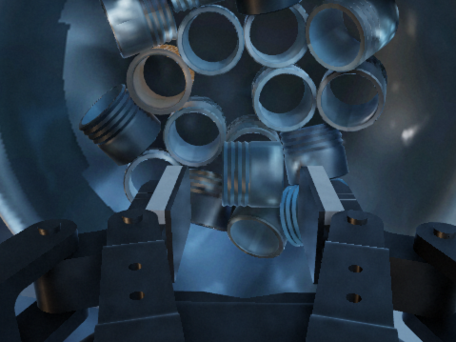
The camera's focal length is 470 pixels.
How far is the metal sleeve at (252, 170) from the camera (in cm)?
19.5
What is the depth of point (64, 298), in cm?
11.0
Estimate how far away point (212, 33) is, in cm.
22.2
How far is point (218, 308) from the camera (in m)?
0.084
